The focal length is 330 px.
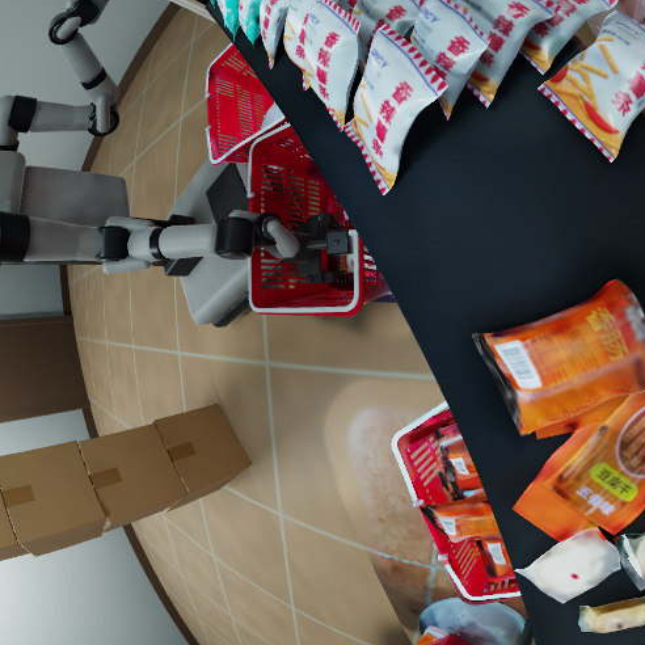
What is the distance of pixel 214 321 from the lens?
109.4 centimetres

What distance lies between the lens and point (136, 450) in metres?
0.94

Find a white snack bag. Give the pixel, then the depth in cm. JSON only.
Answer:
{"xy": [449, 33], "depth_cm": 18.4}

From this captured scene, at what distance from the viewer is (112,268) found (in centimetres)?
56.3

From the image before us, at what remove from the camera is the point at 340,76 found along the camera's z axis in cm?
28.9

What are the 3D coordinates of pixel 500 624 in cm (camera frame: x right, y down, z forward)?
(53.7, 89.9, 60.6)

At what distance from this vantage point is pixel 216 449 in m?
1.15

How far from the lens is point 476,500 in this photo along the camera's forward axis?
0.40m

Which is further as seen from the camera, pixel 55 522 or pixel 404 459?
pixel 55 522

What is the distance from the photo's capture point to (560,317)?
222 millimetres

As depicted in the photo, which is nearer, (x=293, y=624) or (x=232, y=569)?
(x=293, y=624)

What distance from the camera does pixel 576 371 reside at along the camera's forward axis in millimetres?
205

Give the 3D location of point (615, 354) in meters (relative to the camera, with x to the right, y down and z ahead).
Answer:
(0.223, 0.025, 0.186)

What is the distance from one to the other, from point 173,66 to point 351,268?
1934mm

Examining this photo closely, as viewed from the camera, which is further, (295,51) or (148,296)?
(148,296)

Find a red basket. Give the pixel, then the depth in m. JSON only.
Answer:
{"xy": [447, 644], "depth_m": 0.539}

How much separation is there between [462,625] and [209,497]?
4.167 ft

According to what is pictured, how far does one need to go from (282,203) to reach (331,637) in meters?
1.74

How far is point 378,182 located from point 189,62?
1.87 metres
